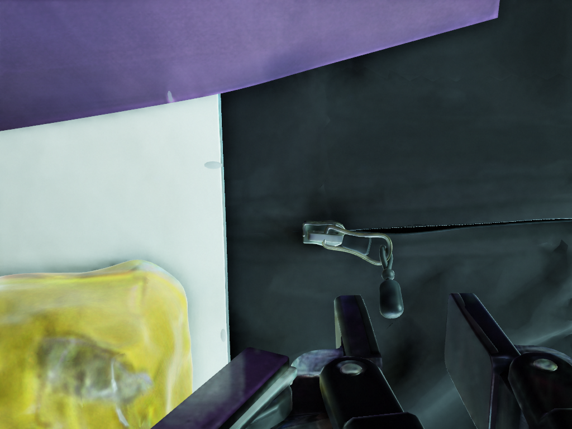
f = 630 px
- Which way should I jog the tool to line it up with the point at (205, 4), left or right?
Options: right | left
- left
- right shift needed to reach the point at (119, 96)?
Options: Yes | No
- No
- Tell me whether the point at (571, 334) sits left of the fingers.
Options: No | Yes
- No
